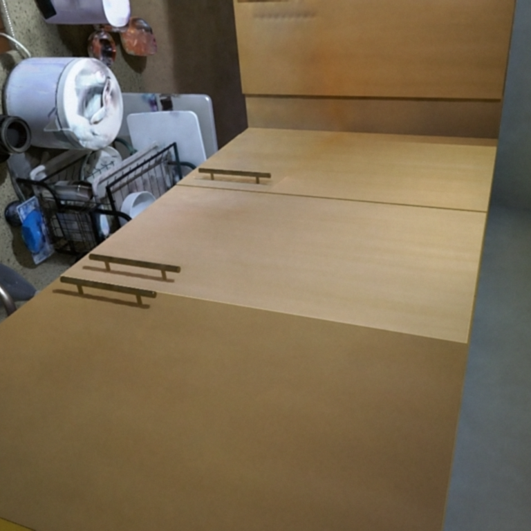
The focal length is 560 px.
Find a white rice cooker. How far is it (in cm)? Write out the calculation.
Pixel: (61, 95)
Edges: (3, 104), (122, 104)
Apparent span = 122 - 3 = 119 px
Physical span ≈ 33.6 cm
Distance from the camera = focal length * physical span / apparent span = 560 * 33.6 / 119 = 158.1 cm
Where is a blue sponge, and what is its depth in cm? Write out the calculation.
Pixel: (35, 235)
Edges: (29, 213), (36, 252)
Apparent span = sqrt((36 - 29)^2 + (252 - 213)^2) = 40 px
Physical span ≈ 12.1 cm
Distance from the camera = focal length * physical span / apparent span = 560 * 12.1 / 40 = 169.4 cm
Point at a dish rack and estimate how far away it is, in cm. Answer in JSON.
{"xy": [148, 168], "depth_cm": 190.8}
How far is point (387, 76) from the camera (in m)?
1.58
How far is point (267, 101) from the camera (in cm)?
176.6
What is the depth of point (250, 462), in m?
0.68
